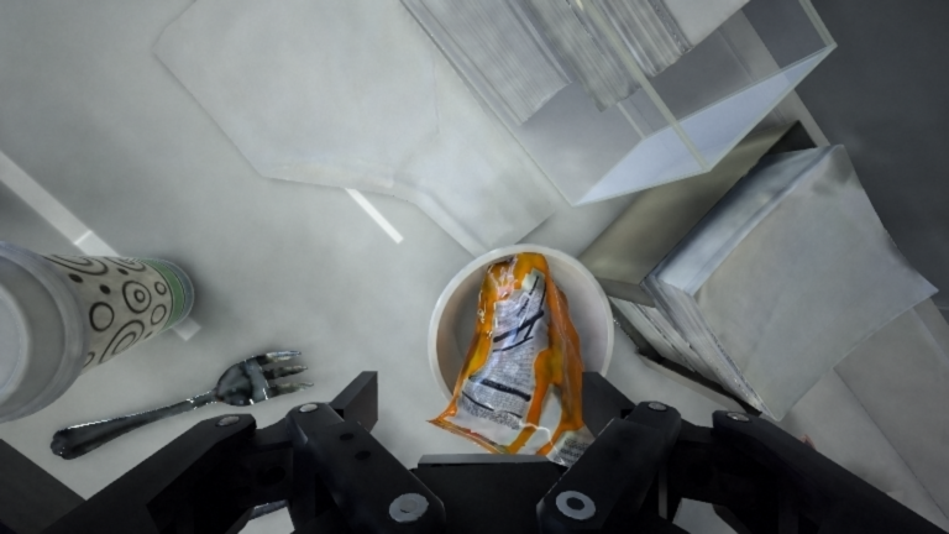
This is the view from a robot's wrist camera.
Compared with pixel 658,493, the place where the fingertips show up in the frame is higher.
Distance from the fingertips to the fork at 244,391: 240 millimetres.
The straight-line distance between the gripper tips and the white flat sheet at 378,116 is 244 millimetres.
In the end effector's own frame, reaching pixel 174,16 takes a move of 239 millimetres left, 250 millimetres up and 110 millimetres forward.
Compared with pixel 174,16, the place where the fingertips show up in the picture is lower.
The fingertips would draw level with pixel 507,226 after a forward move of 157 millimetres.
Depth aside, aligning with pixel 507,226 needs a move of 28 millimetres right and 90 millimetres up.
